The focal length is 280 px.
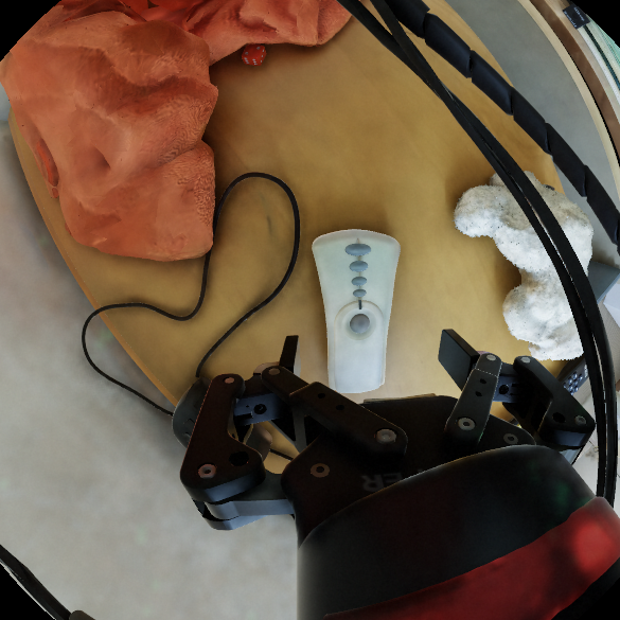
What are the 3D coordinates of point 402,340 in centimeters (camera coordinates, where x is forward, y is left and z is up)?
(23.5, -8.1, -2.7)

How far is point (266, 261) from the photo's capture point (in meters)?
0.214

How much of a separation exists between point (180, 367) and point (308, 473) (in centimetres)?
21.9

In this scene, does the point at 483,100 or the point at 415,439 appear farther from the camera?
the point at 483,100

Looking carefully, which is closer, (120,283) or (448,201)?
(448,201)

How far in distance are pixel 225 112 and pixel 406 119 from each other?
144 mm

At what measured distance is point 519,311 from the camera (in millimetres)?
186

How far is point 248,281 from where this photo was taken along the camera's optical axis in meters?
0.219

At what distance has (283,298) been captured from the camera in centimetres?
22.3

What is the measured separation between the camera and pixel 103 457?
18.1 cm

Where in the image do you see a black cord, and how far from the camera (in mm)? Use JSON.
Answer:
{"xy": [226, 334], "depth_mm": 229}

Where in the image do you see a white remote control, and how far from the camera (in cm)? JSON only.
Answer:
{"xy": [368, 255], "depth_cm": 18.2}

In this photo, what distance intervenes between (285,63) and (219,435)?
0.251 meters

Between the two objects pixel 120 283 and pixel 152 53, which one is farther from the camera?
pixel 120 283

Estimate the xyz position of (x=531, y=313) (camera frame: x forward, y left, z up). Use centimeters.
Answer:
(18.2, -18.7, -0.2)

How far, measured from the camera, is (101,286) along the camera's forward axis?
220mm

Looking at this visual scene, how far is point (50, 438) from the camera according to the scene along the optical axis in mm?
143

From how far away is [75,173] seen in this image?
0.137 metres

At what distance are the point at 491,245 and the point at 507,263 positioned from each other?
27 millimetres
